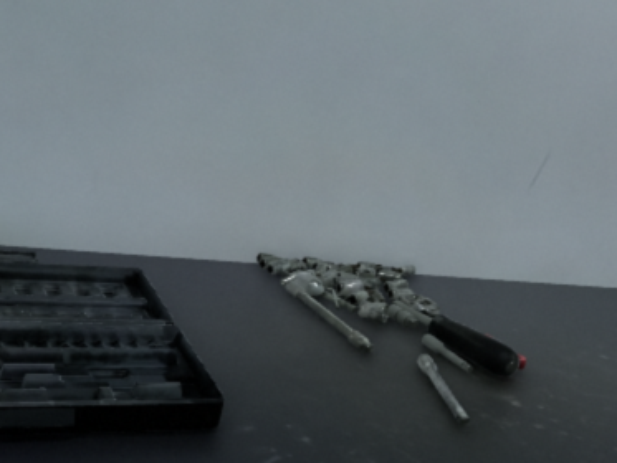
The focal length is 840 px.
From where this photo was taken, how far away is the medium silver extension bar seen at [437, 381]?
(a) 134 mm
(b) 290 mm
(c) 624 mm
(d) 1346 mm
-> (c)
Distance of the long silver bar seen at [296, 291] from the lens?
(a) 354 mm
(b) 763 mm
-> (b)
Of the black handled driver seen at [483, 353] and the black tool case seen at [73, 329], which has the smaller depth?
(a) the black handled driver
(b) the black tool case
-> (b)
Q: distance between the point at [4, 253] and the black handled driver seen at [483, 353]?
(a) 154 mm
(b) 394 mm
(c) 630 mm
(d) 246 mm
-> (b)
